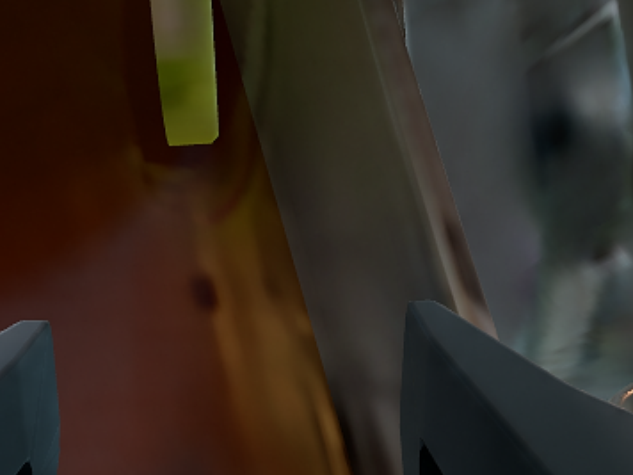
Operator: does pixel x=365, y=262 exceed 0.1 m in distance from the camera
Robot: Yes.
Operator: Find the distance between pixel x=75, y=417 and pixel x=146, y=301. [meters]
Robot: 0.033 m.
Operator: does pixel x=146, y=301 sit further than 0.47 m away from the lens
Robot: No.
Operator: Compute the depth of pixel x=75, y=417 in camera coordinates. [meters]
Robot: 0.246 m.
Operator: Please tell me the depth of pixel x=208, y=175 as seen from the camera. [meters]
Robot: 0.299 m.
Operator: Where along the depth axis is pixel x=248, y=474, counting from the camera, in meters?
Robot: 0.266 m.
Operator: Any idea how far pixel x=365, y=262 is from pixel x=500, y=148, in meters?
Robot: 0.056 m.
Operator: Estimate, in the real 3D scene, the distance from pixel x=208, y=175 to pixel x=248, y=474. [meters]
Robot: 0.070 m.
